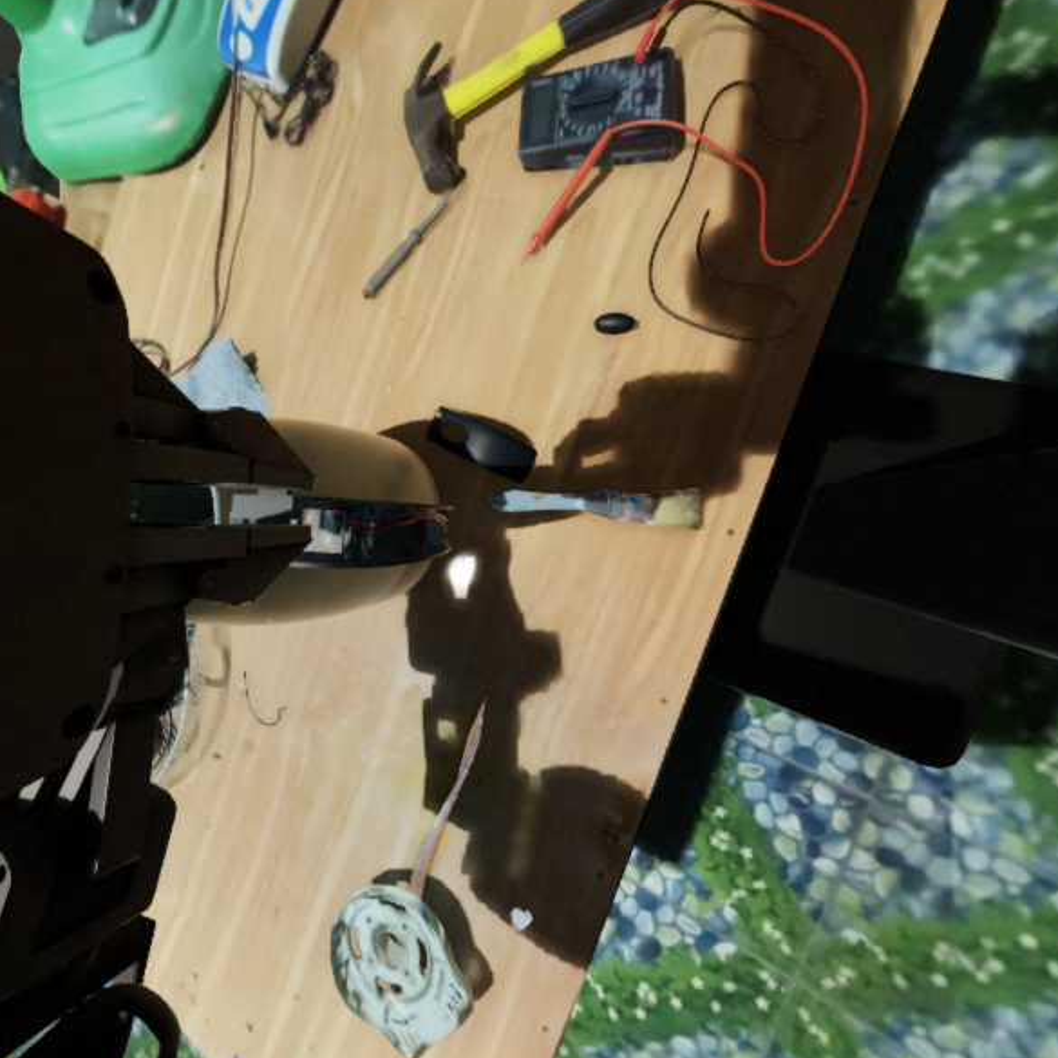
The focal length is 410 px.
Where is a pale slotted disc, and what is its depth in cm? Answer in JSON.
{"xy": [396, 963], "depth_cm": 34.7}
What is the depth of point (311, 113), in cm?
42.0
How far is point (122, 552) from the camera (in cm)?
6.9
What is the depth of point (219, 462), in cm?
10.9
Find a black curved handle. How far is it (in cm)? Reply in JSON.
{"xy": [512, 451], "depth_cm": 32.7}
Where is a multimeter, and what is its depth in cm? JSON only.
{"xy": [617, 89], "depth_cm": 31.0}
